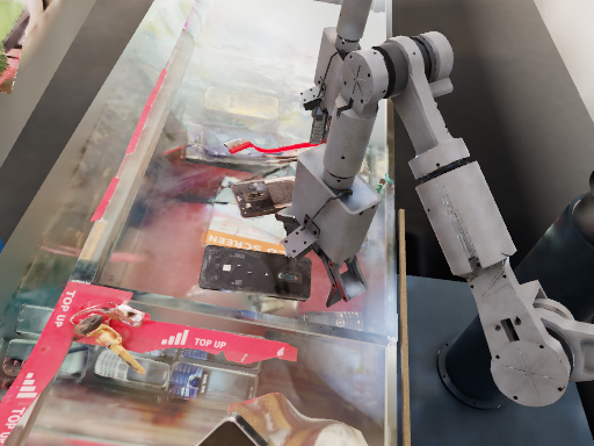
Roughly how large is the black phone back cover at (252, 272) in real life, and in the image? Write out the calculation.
True span ~ 16.0 cm
Edges: (202, 266), (310, 280)
Span in the image = sqrt((310 - 202)**2 + (280 - 266)**2) = 109 px
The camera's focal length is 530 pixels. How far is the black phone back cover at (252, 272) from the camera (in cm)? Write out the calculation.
Distance = focal length * true span / span in the image = 530 * 16.0 / 109 = 77.8 cm
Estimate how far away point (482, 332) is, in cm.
111.3
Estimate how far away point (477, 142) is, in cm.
228.8
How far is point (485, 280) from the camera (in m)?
0.452
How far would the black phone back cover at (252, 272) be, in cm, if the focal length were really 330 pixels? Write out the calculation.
Distance = focal length * true span / span in the image = 330 * 16.0 / 109 = 48.4 cm
